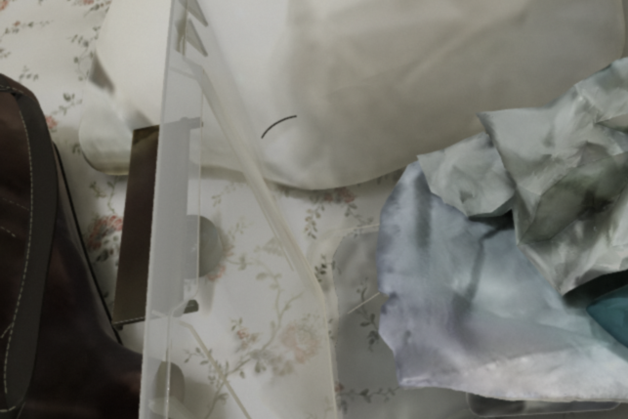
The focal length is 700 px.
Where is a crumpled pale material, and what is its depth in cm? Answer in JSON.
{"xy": [543, 185], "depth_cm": 37.9}
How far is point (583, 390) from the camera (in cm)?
37.5
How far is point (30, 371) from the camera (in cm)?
38.8
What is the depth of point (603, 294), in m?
0.416
